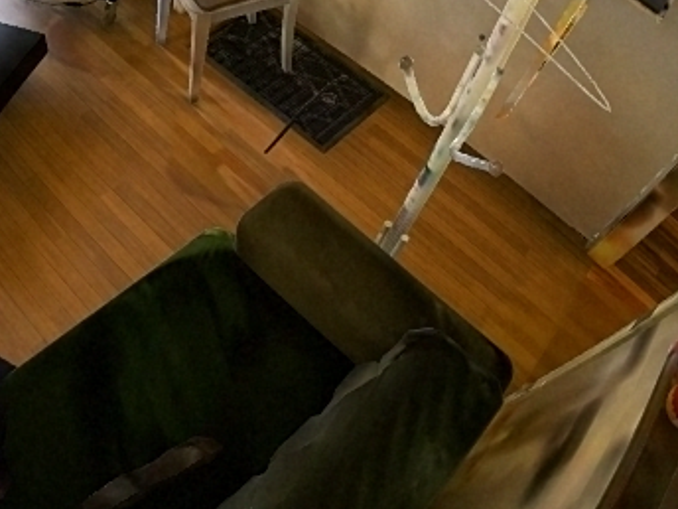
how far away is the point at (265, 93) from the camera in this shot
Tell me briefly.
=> Roughly 2.18 meters.
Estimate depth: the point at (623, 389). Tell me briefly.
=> Depth: 0.99 meters.
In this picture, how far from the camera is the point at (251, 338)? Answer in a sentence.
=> I'd estimate 1.13 meters.
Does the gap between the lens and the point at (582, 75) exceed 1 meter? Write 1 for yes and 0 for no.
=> 1
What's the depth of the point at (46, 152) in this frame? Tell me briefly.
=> About 1.83 meters.
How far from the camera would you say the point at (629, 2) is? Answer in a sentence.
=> I'd estimate 1.45 meters.
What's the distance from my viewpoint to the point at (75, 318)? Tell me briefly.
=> Roughly 1.60 meters.
